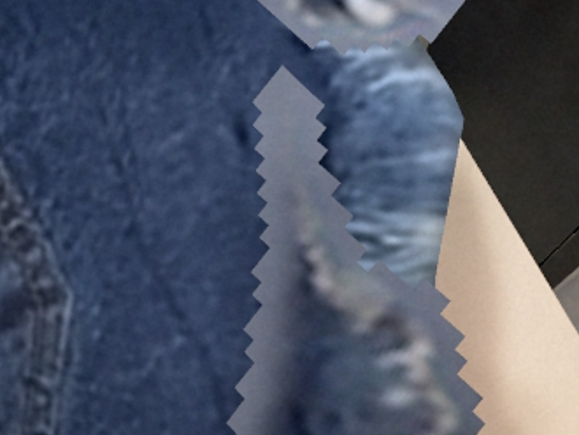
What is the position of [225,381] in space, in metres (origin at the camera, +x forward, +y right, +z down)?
(0.206, -0.012, 0.031)

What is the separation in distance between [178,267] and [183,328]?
0.012 m

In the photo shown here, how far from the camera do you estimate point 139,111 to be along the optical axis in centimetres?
22.3

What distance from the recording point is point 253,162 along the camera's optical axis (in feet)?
0.685

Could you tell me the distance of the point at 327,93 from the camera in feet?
0.669

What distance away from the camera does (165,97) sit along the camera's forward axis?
0.221 m

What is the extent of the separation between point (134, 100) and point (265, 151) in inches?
1.33

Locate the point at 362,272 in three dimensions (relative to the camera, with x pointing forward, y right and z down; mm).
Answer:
(197, 13, 10)

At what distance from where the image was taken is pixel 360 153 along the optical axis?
0.200 metres

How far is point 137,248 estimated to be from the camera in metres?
0.218

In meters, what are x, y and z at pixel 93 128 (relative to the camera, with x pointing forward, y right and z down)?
(0.231, -0.041, -0.018)

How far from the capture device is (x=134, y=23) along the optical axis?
0.752ft

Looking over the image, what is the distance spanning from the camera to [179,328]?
0.698 feet

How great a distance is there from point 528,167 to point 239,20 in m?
0.647

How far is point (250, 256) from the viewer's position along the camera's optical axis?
20.7 centimetres
